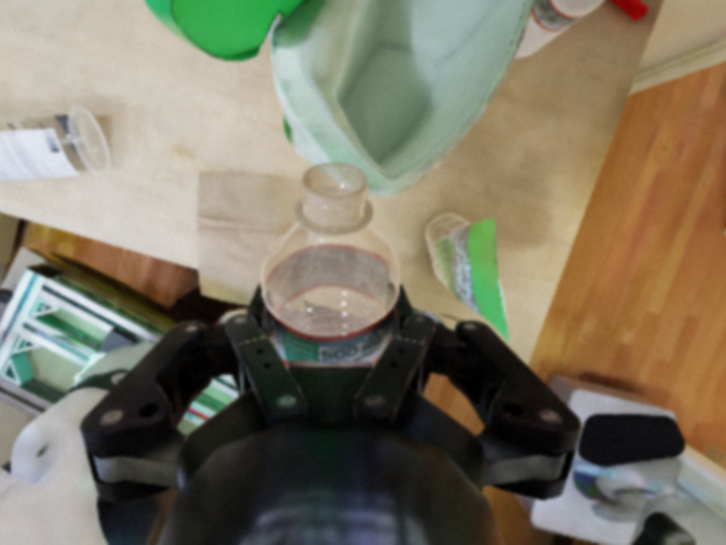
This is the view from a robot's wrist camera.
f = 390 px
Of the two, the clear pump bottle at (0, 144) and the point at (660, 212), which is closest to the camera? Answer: the clear pump bottle at (0, 144)
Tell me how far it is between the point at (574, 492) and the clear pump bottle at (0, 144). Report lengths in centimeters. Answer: 192.5 cm
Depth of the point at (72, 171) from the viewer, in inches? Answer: 19.1 in
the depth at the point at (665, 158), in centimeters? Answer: 155.9 cm
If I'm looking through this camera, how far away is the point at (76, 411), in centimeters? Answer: 46.9 cm
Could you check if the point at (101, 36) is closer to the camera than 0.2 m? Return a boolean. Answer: false
